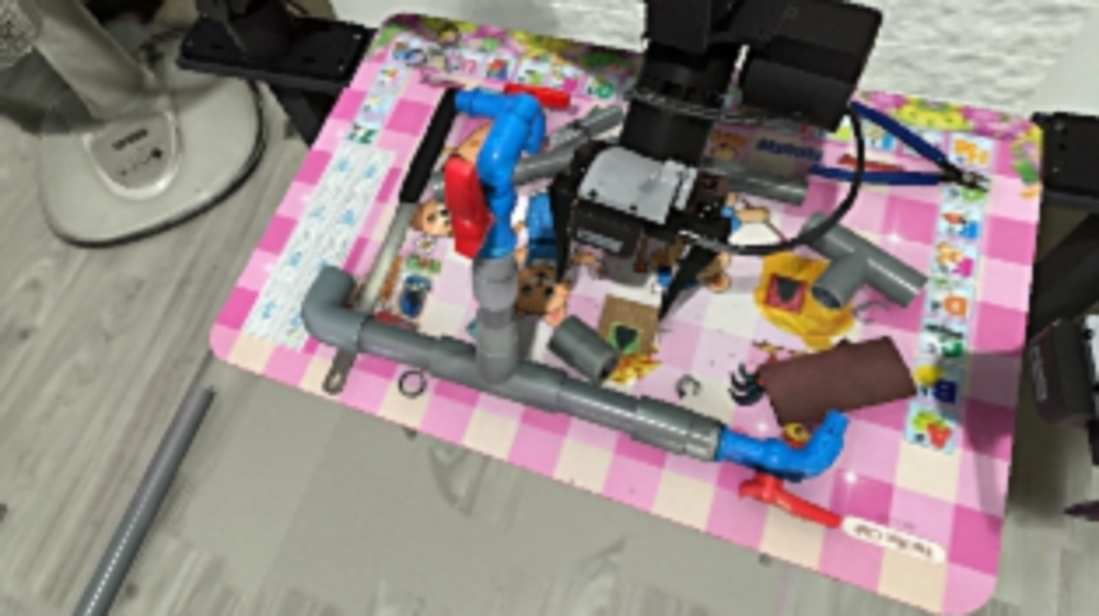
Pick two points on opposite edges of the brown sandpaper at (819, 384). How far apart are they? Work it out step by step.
Actual span ≈ 9.8 cm
Endpoints: (767, 396), (906, 364)
Span in pixels = √((906 - 767)² + (396 - 364)²) = 143 px
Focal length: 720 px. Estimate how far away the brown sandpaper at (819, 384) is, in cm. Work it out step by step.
Depth = focal length × actual span / span in pixels = 720 × 9.8 / 143 = 49.3 cm
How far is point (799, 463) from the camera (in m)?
0.465
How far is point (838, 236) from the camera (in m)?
0.530
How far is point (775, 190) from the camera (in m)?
0.565
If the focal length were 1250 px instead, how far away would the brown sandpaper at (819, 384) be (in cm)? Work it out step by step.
Depth = focal length × actual span / span in pixels = 1250 × 9.8 / 143 = 85.7 cm
